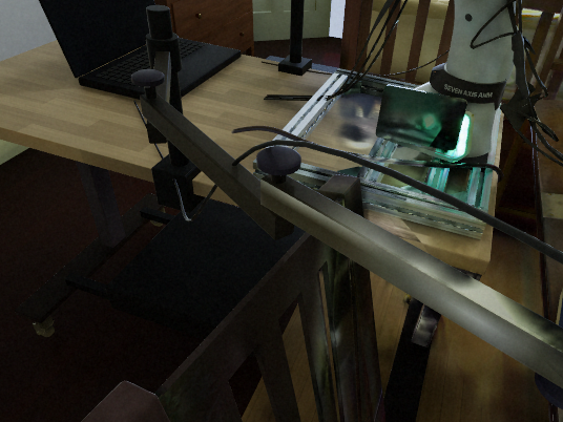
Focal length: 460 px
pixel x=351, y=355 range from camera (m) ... 0.56
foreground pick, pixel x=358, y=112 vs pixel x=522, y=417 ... pixel x=358, y=112
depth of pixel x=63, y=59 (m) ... 1.28
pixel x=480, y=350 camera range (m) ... 1.45
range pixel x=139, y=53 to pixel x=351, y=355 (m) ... 1.04
